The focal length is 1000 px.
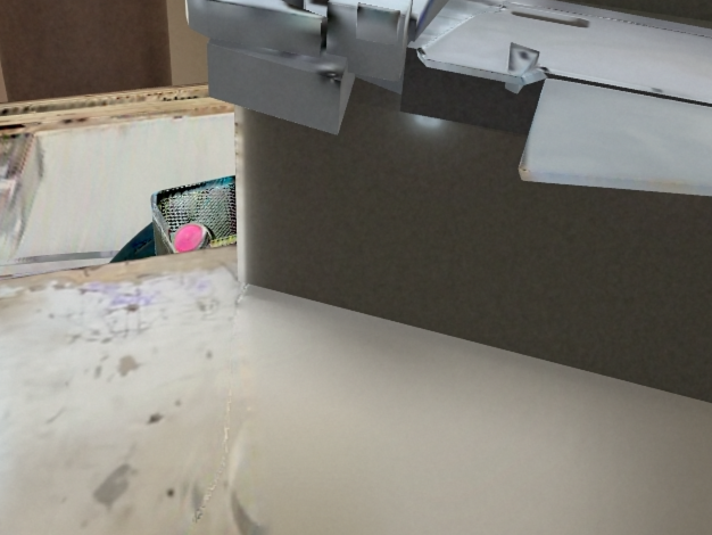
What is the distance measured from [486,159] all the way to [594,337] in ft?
0.40

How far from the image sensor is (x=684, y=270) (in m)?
0.50

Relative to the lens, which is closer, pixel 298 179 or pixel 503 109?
pixel 503 109

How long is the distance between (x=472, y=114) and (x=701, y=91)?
0.10 m

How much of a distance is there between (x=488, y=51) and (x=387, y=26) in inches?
2.20

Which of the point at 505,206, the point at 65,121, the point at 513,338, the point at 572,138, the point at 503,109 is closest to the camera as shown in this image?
the point at 572,138

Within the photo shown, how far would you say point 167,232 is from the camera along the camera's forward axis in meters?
0.73

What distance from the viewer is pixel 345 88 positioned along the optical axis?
0.47 m

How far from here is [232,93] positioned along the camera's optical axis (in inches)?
18.98

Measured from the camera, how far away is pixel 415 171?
1.669ft

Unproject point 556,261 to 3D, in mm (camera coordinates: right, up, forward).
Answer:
(104, 3, 518)

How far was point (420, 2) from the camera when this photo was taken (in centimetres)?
48.4

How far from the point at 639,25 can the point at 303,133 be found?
20.3cm

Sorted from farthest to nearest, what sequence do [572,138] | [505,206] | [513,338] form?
[513,338], [505,206], [572,138]

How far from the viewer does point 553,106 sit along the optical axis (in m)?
0.42

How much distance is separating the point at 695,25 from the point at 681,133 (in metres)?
0.21

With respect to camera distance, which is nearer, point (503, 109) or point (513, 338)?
point (503, 109)

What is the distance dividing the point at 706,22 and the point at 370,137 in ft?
0.74

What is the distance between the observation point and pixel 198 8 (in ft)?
1.52

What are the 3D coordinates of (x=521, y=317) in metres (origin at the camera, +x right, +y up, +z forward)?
(0.090, -0.027, 0.548)

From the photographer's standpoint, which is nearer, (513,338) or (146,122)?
(513,338)

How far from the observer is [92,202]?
2.655ft

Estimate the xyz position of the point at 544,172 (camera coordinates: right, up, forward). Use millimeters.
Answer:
(66, 33, 352)
